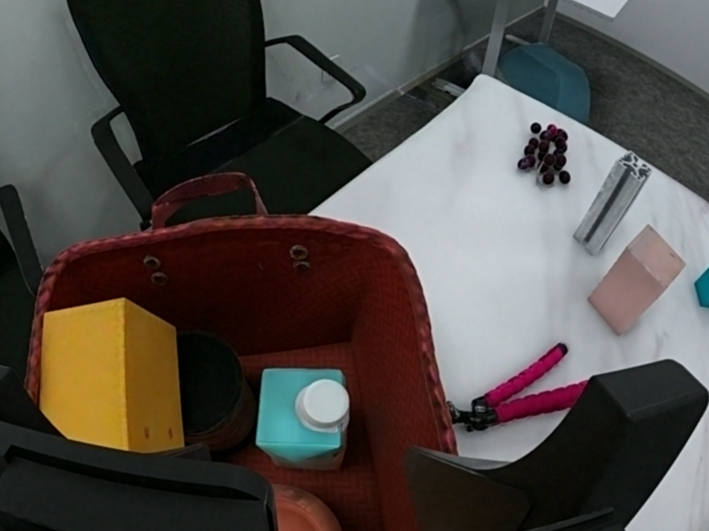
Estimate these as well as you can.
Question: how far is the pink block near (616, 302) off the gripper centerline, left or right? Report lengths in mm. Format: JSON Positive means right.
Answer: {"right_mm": 335}

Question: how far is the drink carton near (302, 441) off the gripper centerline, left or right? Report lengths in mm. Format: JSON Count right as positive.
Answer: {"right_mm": -4}

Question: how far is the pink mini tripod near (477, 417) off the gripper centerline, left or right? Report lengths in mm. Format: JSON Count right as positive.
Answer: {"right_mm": 146}

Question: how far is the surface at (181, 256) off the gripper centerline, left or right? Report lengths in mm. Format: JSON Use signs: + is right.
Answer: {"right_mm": -96}

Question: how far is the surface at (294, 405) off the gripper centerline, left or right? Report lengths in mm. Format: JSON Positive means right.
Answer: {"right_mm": -9}

